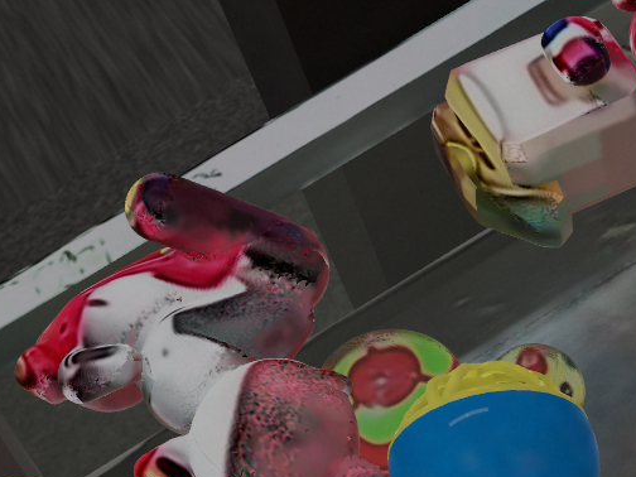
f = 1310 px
Depth of the red white toy at <160, 329> from the viewer in centimetres? A rough figure will do. Digits only. -> 46
Give an estimate of the distance between the red white toy at <160, 329> and the blocky toy at <514, 164>. Use centimetres. A rough figure will do. Digits only. -> 14
what is distance of the blocky toy at <514, 164> to the camera
Use centimetres. A rough figure will do. Digits only. -> 46
What's the camera depth reading for the surface at <478, 207> in centimetres? A rough figure will do. Digits only. -> 48
Distance of the surface at <574, 67> from the lens in centimetres? A rough figure will do. Digits only. -> 44
what's the real distance the surface at <574, 67> to the surface at <143, 379>
Use centimetres. A rough figure will do. Digits only. -> 18
Range to the surface at <319, 276> in centimetres? A rough figure will do. Digits only. -> 48
what is distance of the surface at <143, 379> to the camera
Use centimetres. A rough figure will do. Digits only. -> 46
